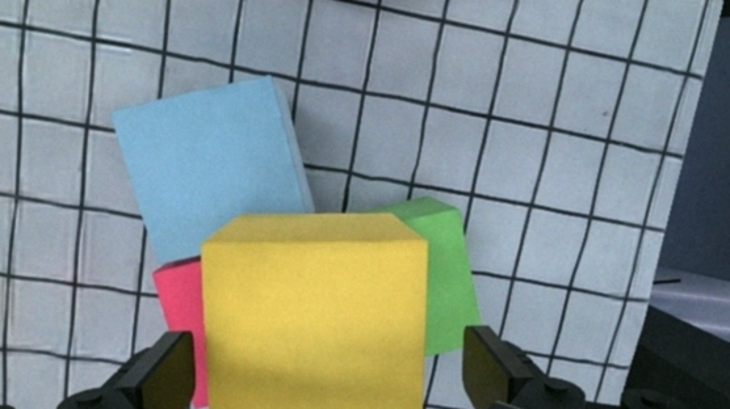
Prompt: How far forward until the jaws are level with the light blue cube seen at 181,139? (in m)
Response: about 0.063 m

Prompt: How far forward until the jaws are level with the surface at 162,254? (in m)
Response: about 0.063 m

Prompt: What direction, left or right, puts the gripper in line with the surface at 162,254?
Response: left

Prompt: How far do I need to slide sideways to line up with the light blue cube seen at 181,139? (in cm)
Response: 6.5 cm left

